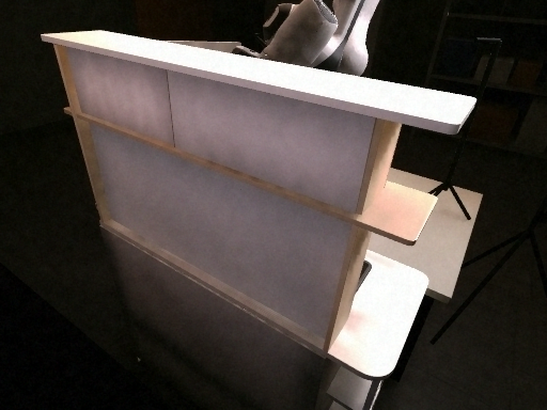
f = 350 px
Measured from the camera, the surface at column 465, row 340 is 1267 mm away.
Relative to the camera, the surface at column 305, row 79 sits at a depth of 443 mm.
The depth of the surface at column 153, row 264 is 768 mm.
The z-distance from the camera to the surface at column 175, row 374 is 977 mm.
